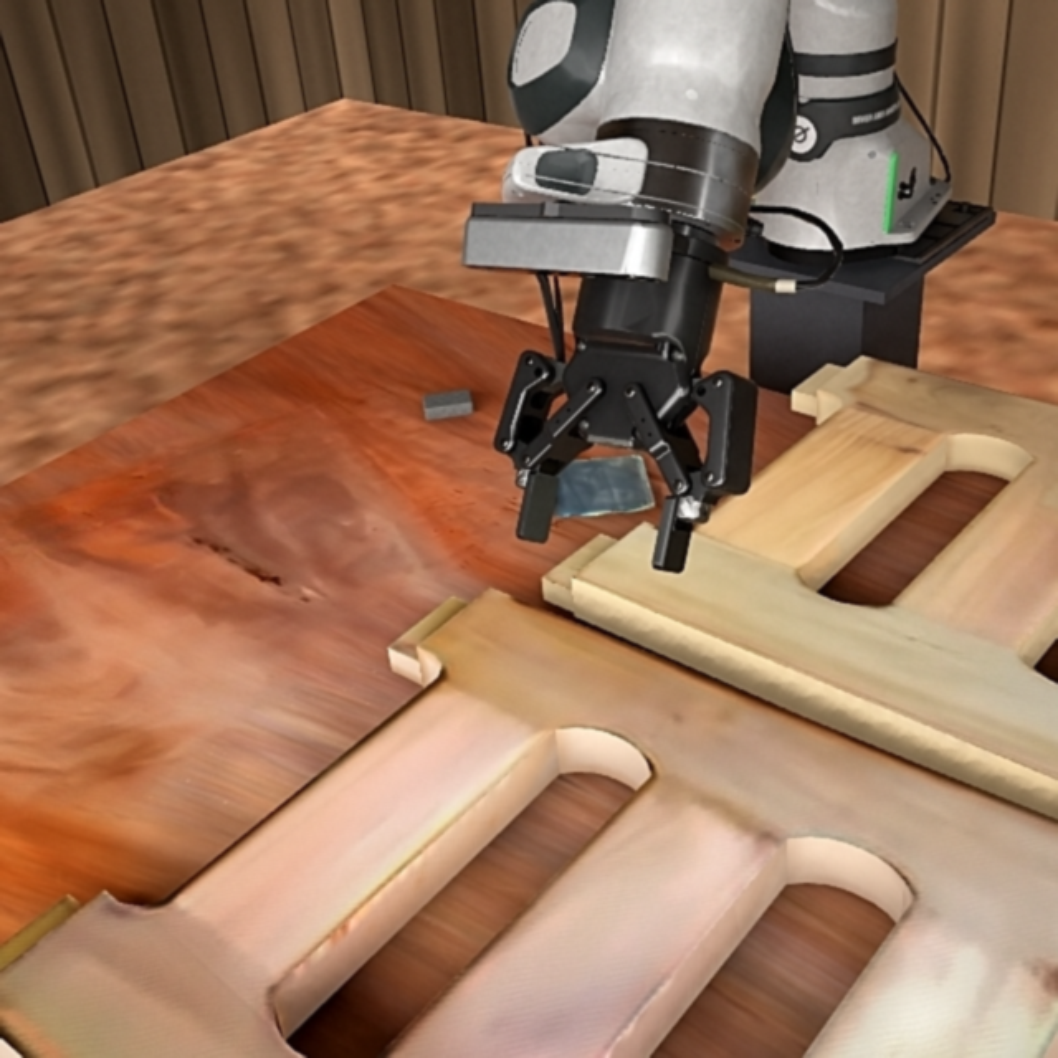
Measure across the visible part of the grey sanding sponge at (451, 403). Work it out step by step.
Actual span ≈ 4.2 cm
Edge pixels: (424, 408), (472, 401)
Span in pixels = √((472 - 424)² + (408 - 401)²) = 49 px
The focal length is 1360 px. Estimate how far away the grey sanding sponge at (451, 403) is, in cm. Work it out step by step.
Depth = focal length × actual span / span in pixels = 1360 × 4.2 / 49 = 116.6 cm
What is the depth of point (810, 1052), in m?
0.583
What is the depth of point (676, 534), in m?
0.692
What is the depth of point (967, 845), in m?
0.674
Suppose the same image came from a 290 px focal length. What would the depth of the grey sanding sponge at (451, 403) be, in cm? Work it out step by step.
Depth = focal length × actual span / span in pixels = 290 × 4.2 / 49 = 24.9 cm
